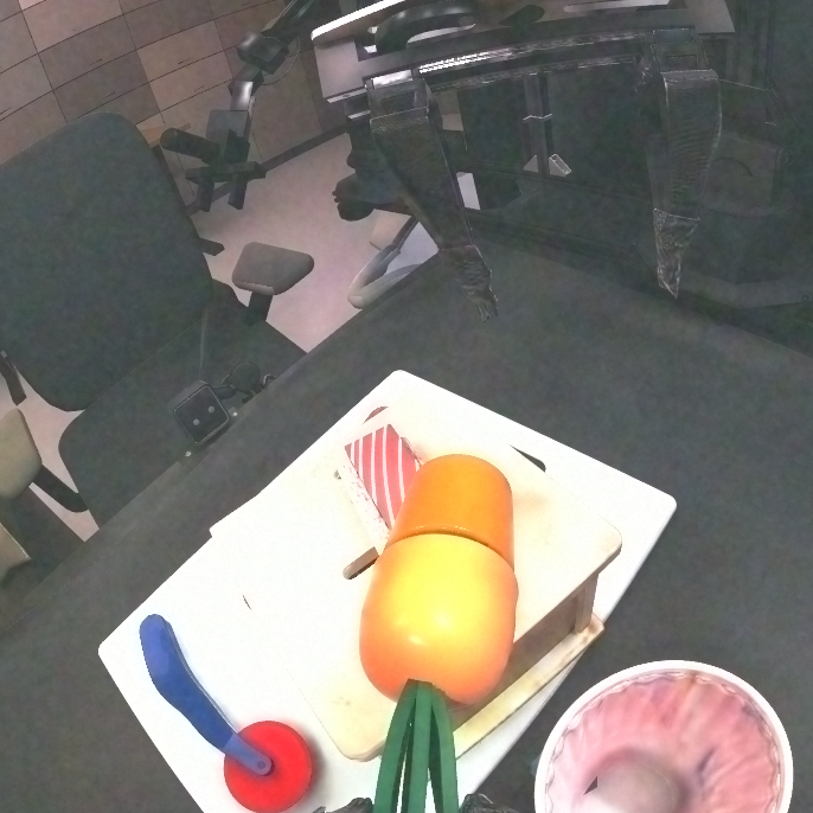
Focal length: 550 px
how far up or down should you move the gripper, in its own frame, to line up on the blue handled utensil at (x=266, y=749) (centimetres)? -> 10.3 centimeters down.
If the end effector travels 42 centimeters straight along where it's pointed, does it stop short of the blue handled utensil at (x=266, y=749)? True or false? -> False.
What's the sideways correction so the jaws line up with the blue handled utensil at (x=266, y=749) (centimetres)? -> 9.4 centimeters to the left.
